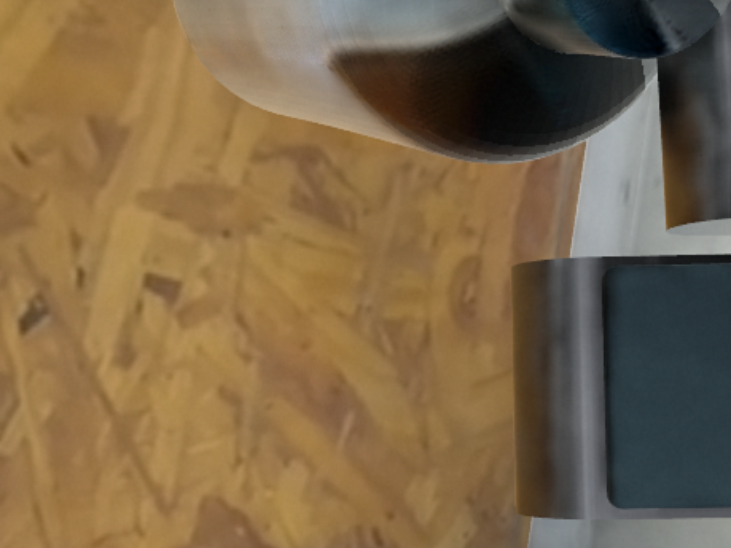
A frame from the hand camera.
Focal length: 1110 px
What depth does the camera see the surface at column 543, row 270 at? Roughly is fine. Spell it out.

Ten centimetres.

Kindly provide the distance between the surface at column 440, row 203 and the surface at column 433, row 78. Roughly is fine. Spell it out.

Twenty-two centimetres.

Find the depth of the surface at column 440, row 203. Roughly is fine. Spell it out.

Thirty-five centimetres.

Please report the distance between the lens and the surface at column 123, row 185. Roughly is fine. Spell it out.

Twenty-nine centimetres.

does the surface at column 53, row 508 exceed 40 centimetres in distance from the camera
True or false?

False.

Which lies at a shorter distance from the camera: the surface at column 97, row 209 or the surface at column 433, row 78?

The surface at column 433, row 78.

Estimate how far from the lens the surface at column 117, row 121 is. Roughly is fine. Spell it out.

Twenty-nine centimetres.

